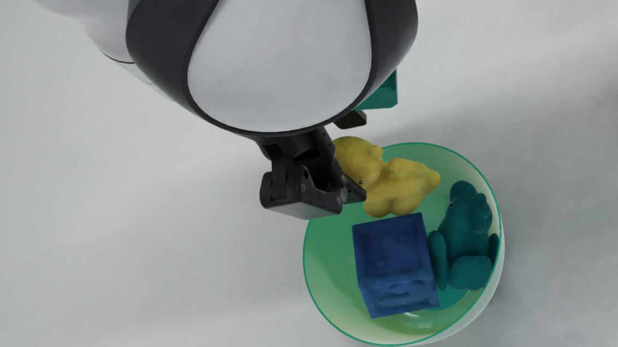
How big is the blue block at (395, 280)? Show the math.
Physical size ~ 7.3 cm
Edges: (384, 219), (402, 313)
Apparent size = sqrt((402 - 384)**2 + (313 - 219)**2) = 96 px
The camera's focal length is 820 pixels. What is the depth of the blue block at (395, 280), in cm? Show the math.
Depth = focal length * physical size / apparent size = 820 * 7.3 / 96 = 62.4 cm
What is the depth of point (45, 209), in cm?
86.6
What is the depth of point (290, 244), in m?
0.716
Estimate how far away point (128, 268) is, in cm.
78.5
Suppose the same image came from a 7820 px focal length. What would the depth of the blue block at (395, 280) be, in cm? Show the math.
Depth = focal length * physical size / apparent size = 7820 * 7.3 / 96 = 594.6 cm
